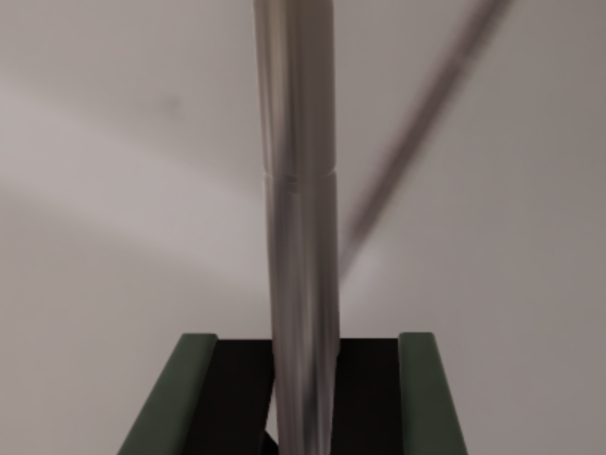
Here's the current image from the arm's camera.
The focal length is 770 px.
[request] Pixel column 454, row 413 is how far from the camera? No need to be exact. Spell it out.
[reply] Eight centimetres.
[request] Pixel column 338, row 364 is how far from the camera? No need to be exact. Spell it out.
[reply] Nine centimetres.
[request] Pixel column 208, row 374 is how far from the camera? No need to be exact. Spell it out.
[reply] Nine centimetres.
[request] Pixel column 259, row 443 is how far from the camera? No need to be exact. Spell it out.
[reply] Eight centimetres.
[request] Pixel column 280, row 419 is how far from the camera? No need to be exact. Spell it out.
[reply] Ten centimetres.
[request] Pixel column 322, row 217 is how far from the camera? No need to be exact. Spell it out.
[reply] Eight centimetres.
